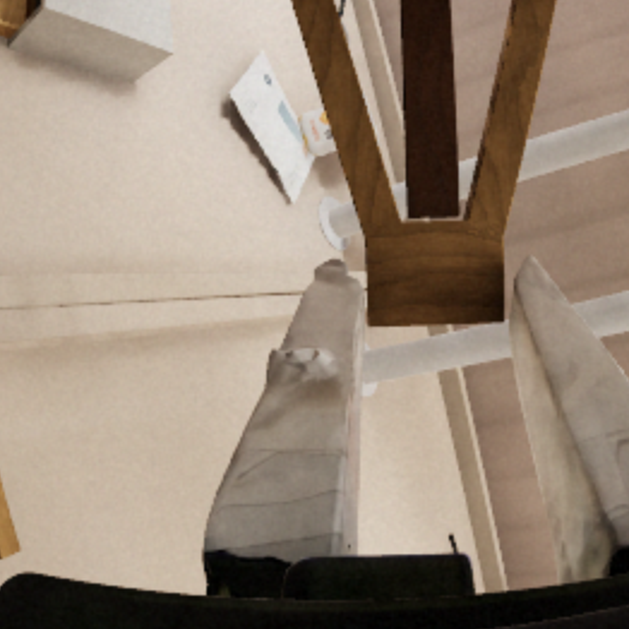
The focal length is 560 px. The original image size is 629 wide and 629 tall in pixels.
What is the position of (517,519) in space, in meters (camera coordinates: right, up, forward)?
(0.261, -0.275, 0.677)

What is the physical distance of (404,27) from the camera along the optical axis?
11.9 cm

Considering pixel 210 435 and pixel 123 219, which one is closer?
pixel 123 219

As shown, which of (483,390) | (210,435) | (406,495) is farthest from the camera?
(483,390)

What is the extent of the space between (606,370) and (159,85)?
1.299ft

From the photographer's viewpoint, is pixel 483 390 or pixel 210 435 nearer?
pixel 210 435

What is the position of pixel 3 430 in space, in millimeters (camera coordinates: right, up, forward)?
(-160, -59, 255)

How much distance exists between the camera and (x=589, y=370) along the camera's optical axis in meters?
0.086

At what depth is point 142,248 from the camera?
0.357 m

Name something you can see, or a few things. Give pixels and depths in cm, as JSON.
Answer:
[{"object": "white flat packet", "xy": [265, 123], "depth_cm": 47.4}]

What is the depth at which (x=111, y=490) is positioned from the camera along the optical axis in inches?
11.82

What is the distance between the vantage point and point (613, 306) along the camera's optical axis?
40.6 cm

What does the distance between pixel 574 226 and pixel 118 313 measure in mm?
535

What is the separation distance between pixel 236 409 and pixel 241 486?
33.4cm

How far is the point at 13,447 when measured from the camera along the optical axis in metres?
0.258

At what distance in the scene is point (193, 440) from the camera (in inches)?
14.22

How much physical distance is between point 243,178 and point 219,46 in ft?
0.424

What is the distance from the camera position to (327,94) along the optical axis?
12.3 centimetres
